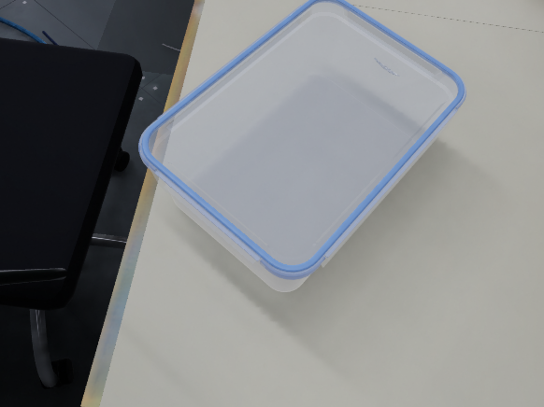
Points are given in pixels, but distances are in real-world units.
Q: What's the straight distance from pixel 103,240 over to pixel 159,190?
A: Approximately 71.4 cm
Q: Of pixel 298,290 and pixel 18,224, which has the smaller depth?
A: Pixel 298,290
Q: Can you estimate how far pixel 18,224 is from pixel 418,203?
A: Approximately 55.3 cm
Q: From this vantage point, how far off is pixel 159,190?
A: Approximately 38.7 cm
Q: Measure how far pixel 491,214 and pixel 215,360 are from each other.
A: Approximately 23.2 cm
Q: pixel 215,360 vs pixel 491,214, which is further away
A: Pixel 491,214
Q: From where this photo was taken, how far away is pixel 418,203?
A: Approximately 38.9 cm
